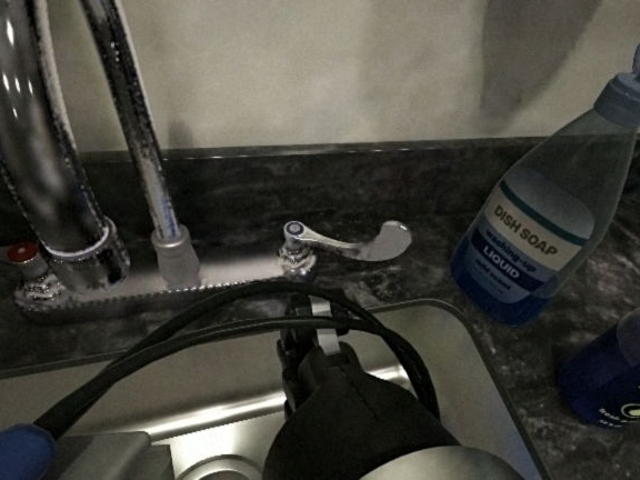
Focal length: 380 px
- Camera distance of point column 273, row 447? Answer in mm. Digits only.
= 143
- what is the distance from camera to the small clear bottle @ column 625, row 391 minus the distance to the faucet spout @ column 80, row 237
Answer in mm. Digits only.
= 141
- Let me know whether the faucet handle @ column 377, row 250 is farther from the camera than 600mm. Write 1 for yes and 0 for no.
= 0
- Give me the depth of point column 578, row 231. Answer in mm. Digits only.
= 269
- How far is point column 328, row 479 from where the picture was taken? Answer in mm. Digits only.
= 110
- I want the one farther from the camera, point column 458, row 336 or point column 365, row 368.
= point column 365, row 368
